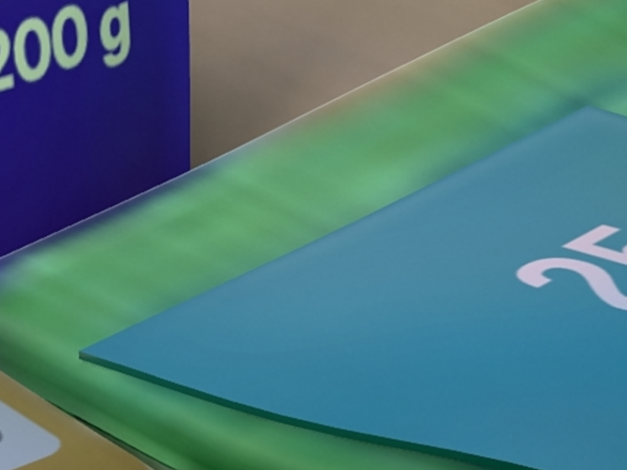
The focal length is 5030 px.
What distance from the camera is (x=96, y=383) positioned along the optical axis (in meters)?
0.743

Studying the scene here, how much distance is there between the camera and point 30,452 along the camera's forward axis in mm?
716

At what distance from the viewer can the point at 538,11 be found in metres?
0.849

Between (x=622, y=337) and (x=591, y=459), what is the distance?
0.107 feet

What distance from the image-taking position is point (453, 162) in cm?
80.2

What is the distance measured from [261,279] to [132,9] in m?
0.083

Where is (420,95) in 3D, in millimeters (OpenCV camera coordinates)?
(17, -23, 822)

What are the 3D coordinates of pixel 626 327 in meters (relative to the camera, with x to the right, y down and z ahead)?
(0.046, 0.014, 0.744)

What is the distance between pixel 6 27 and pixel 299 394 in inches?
4.29

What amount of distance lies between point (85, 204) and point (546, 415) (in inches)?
5.29

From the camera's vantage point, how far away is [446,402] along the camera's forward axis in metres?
0.728

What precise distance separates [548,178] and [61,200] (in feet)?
0.289

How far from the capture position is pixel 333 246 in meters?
0.773

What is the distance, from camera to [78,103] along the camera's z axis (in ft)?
2.711

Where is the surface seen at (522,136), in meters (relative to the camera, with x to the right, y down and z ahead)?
(0.034, -0.016, 0.810)

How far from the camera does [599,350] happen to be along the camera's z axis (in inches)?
29.05

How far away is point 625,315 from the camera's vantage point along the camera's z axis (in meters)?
0.747
